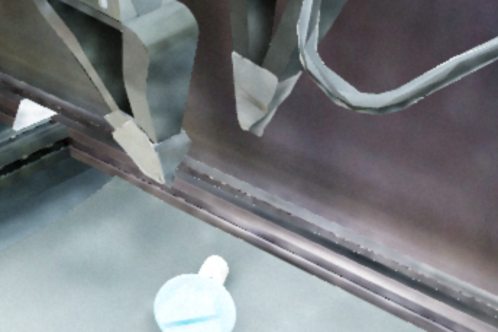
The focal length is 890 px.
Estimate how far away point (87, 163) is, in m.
0.497
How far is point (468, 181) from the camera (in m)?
0.373
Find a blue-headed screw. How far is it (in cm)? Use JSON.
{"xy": [184, 318], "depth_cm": 35.9}
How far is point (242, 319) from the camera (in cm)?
39.4
